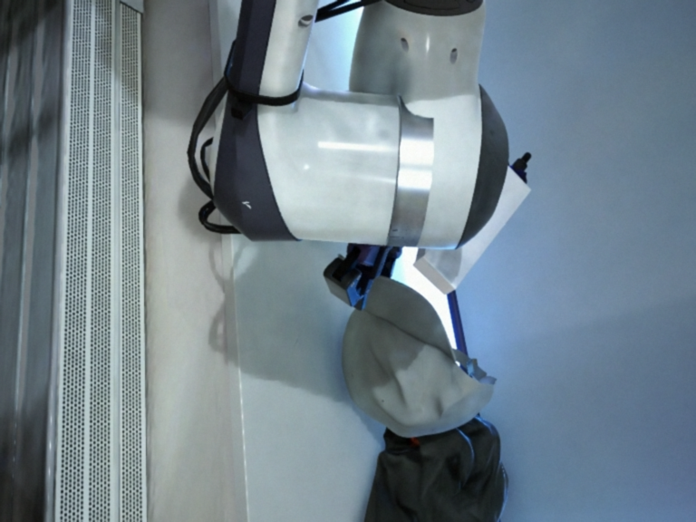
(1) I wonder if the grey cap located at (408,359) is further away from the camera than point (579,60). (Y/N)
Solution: N
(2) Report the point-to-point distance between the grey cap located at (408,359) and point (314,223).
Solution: 35.9 cm
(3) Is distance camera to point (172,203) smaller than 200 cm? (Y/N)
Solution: Y
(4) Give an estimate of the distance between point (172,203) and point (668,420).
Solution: 68.9 cm
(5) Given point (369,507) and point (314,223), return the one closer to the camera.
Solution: point (314,223)
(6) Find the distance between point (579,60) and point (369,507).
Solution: 69.6 cm
